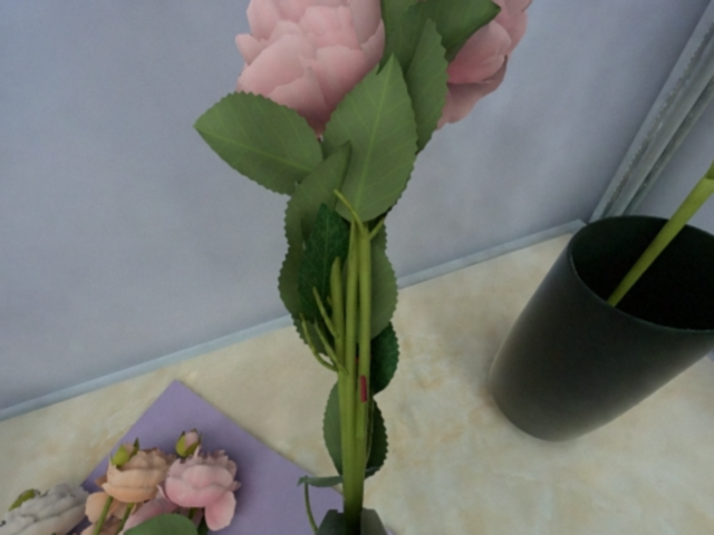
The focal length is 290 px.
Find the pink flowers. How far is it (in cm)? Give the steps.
Position in the image: (192, 503)
Edge pixels: (159, 482), (227, 525)
Span in pixels = sqrt((227 - 159)^2 + (525 - 482)^2) = 80 px
Physical span: about 7.7 cm
Distance from the camera = focal length * physical span / span in pixels = 290 * 7.7 / 80 = 27.9 cm
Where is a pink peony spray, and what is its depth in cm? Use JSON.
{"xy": [387, 71], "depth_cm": 8.7}
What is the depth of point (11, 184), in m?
0.23
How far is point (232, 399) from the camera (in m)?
0.37
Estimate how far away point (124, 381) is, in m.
0.42
